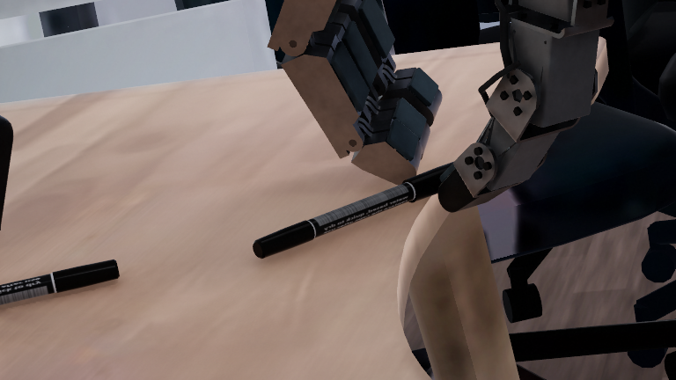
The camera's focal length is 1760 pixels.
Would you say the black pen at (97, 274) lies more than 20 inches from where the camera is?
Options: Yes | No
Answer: Yes
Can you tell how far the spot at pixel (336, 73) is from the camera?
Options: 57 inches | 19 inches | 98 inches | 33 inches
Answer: 33 inches
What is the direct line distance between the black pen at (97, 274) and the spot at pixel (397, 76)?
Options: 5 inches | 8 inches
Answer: 8 inches
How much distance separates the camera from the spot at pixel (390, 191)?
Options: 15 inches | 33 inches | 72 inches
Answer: 33 inches
